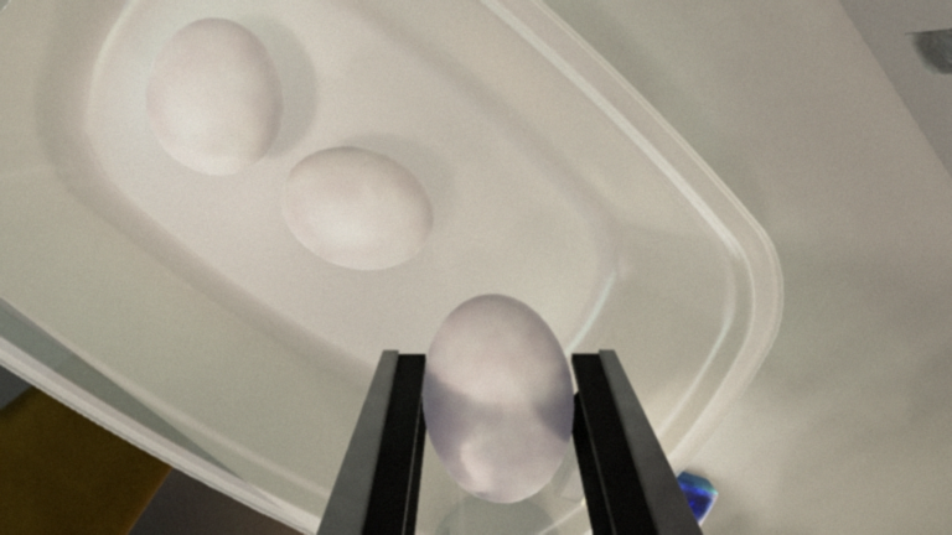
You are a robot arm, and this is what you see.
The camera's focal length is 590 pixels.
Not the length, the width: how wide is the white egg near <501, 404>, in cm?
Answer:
Looks like 4.0 cm.
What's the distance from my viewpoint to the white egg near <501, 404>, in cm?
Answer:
About 14.4 cm.
